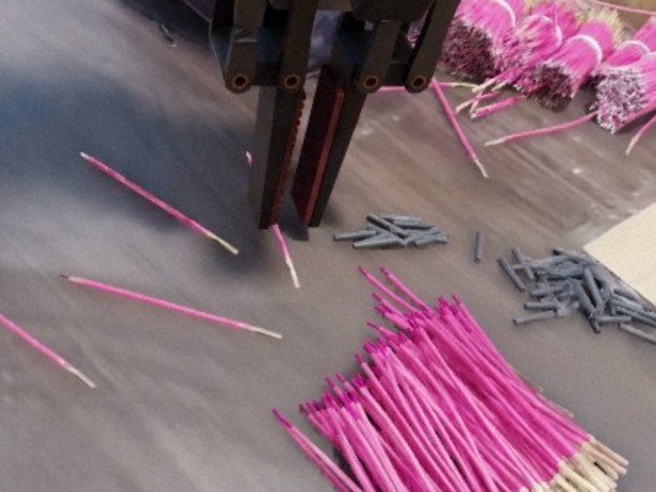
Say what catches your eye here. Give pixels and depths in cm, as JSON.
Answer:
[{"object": "loose dark gray sleeves", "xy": [565, 270], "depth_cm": 41.6}]

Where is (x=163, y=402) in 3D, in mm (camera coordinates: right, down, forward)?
(-59, 57, 319)

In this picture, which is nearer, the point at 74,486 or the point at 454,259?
the point at 74,486

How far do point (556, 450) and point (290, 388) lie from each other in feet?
0.319

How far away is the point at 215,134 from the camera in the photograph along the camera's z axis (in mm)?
447

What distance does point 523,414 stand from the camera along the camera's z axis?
33.1cm

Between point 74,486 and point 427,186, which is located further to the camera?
point 427,186

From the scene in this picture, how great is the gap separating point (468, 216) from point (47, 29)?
253 mm

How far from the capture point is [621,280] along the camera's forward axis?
41.9 cm

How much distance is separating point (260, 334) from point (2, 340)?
98 mm

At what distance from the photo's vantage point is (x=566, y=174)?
48.2 centimetres

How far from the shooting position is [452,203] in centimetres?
44.3

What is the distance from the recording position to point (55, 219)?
0.378 metres

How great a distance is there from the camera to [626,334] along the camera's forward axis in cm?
39.8

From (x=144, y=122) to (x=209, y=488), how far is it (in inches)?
8.25

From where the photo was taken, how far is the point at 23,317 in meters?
0.335

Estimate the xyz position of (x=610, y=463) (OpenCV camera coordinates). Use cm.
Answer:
(9.6, 7.4, 31.2)

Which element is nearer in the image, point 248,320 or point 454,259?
point 248,320
